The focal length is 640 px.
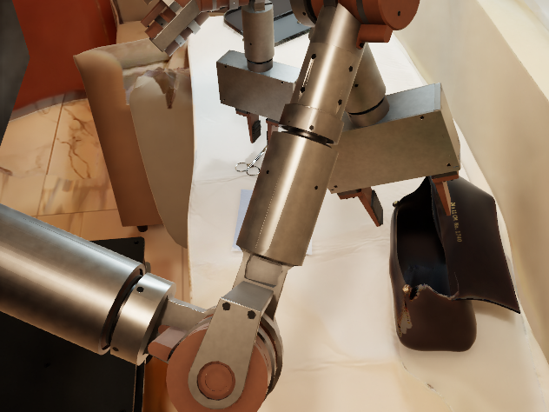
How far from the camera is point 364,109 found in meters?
0.621

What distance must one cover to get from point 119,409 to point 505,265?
0.758 meters

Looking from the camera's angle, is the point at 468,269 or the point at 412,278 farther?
the point at 412,278

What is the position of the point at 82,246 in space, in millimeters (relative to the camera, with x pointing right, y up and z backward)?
(-141, -30, -475)

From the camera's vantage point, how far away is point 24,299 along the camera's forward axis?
1.496 ft

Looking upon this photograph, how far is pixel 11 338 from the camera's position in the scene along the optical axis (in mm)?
1323

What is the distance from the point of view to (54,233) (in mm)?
478

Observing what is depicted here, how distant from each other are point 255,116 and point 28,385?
681mm

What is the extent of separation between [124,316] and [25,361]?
3.106 ft

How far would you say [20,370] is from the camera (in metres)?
1.269

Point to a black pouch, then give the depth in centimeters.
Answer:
(465, 260), 80.6 centimeters

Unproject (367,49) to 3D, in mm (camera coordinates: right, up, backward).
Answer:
(85, 143, -592)

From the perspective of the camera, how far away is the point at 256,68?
1026mm

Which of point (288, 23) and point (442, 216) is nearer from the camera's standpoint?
point (442, 216)

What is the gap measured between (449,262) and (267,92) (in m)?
0.418

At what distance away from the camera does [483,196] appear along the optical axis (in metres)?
0.928

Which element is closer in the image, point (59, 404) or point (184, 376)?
point (184, 376)

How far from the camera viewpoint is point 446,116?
63.6 cm
